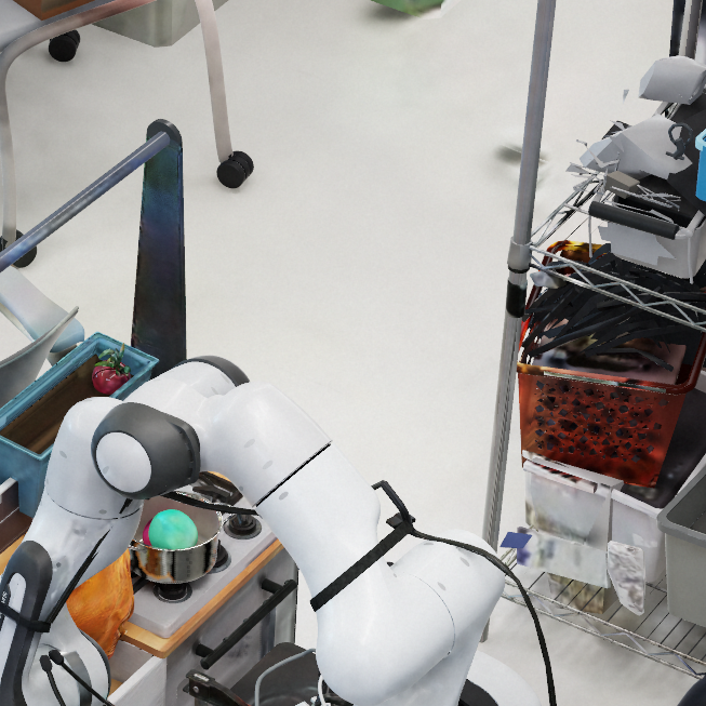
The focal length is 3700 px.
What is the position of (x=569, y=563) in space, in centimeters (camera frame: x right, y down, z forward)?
(32.0, 31.2, 546.7)

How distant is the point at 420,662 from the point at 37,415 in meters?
1.111

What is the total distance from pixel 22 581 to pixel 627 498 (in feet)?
5.240

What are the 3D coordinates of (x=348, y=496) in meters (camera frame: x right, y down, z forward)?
(-0.005, 0.150, 3.845)

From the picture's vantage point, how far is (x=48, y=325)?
5021mm

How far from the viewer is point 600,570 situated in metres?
5.448

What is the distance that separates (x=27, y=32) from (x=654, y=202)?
1.414m

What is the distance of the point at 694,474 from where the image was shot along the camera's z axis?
5.474 metres

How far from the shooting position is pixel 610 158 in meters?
5.093

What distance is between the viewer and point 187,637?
15.348 ft

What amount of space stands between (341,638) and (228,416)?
10.34 inches

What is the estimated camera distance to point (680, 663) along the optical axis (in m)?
5.541

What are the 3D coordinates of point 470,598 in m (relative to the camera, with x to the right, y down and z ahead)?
(0.124, 0.257, 3.873)

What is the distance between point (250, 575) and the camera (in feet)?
15.665

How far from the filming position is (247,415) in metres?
3.848

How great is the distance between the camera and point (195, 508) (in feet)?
15.575
